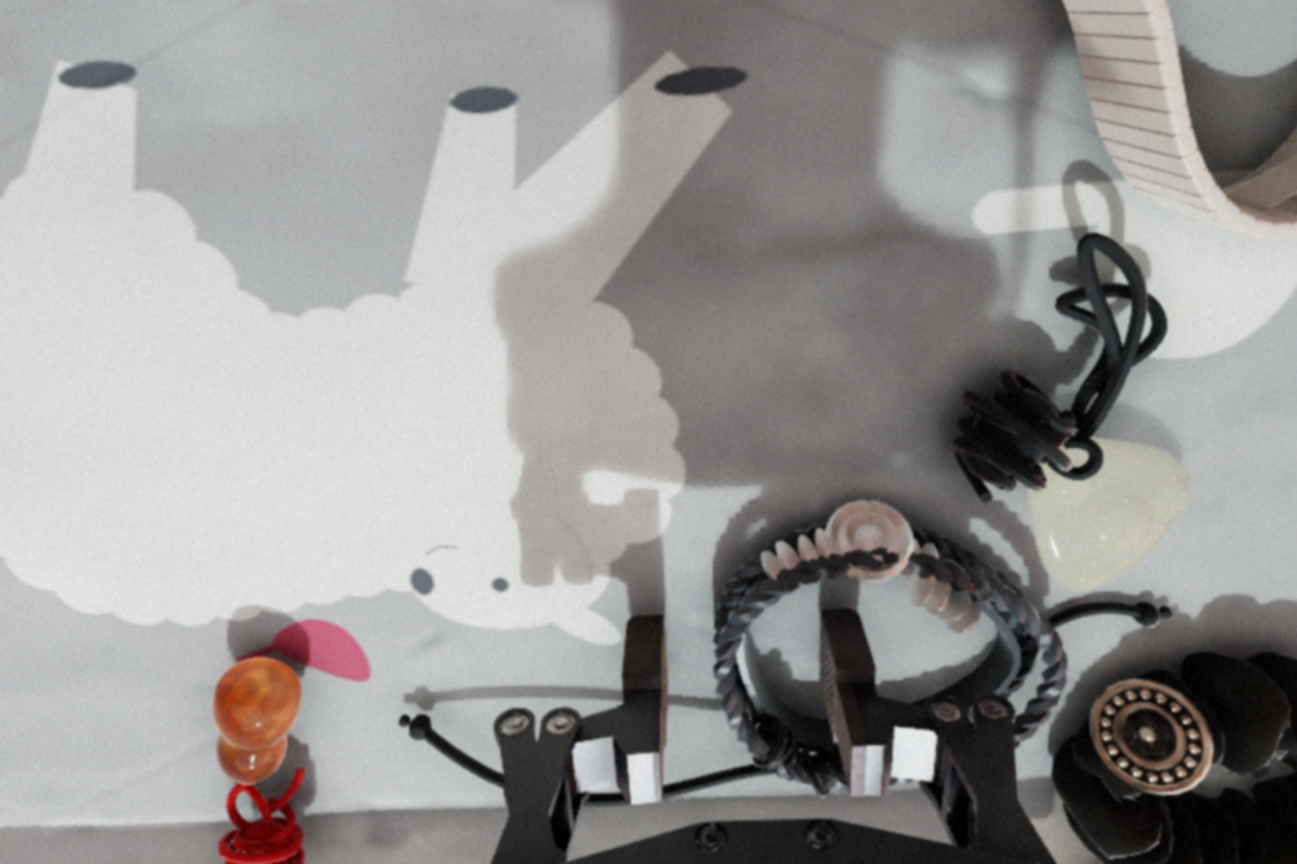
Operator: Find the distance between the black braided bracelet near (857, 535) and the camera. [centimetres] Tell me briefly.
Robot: Somewhere near 15.8 cm.
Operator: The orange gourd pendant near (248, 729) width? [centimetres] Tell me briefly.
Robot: 1.6 cm wide.
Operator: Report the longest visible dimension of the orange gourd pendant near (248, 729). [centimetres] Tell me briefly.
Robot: Around 2.8 cm long.
